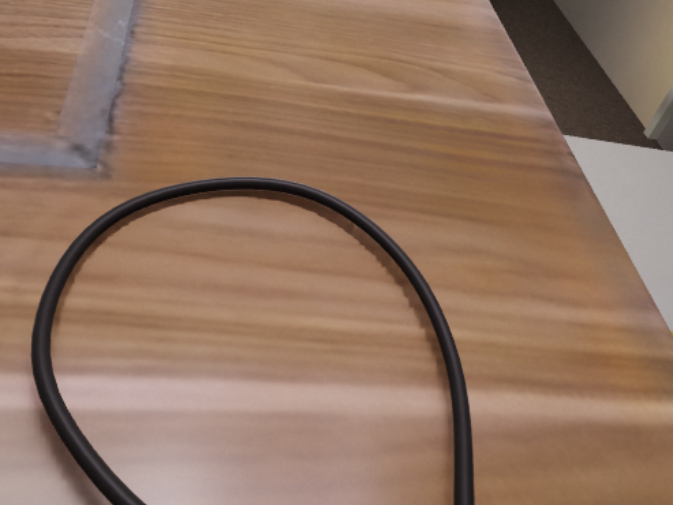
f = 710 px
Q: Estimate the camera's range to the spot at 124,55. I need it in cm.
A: 31.7 centimetres.
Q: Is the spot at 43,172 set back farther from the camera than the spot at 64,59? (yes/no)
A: No.
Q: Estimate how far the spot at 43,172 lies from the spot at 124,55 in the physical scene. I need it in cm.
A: 8.7 centimetres.
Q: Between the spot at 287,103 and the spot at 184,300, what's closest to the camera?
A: The spot at 184,300.
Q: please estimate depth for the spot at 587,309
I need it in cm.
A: 26.7 centimetres.
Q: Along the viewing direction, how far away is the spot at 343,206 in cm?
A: 26.6 centimetres.
